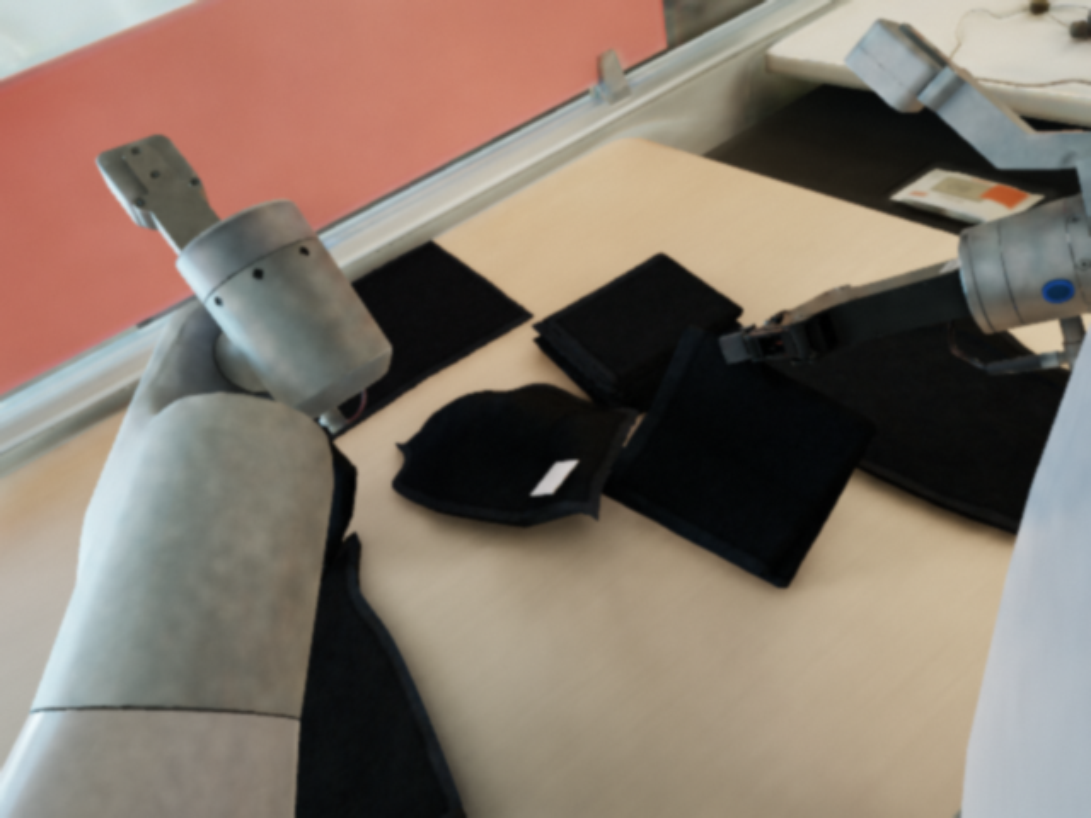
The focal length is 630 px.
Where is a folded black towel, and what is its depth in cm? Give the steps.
Location: (774, 443)
Endpoints: (652, 400), (837, 500)
Span in pixels = √((837 − 652)² + (500 − 400)²) = 210 px
True span ≈ 15.1 cm
Distance from the camera = focal length × true span / span in pixels = 630 × 15.1 / 210 = 45.3 cm
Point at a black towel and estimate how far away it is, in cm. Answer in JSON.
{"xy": [481, 459], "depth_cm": 59.4}
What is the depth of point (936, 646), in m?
0.41
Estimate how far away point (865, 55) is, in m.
0.32
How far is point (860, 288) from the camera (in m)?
0.38
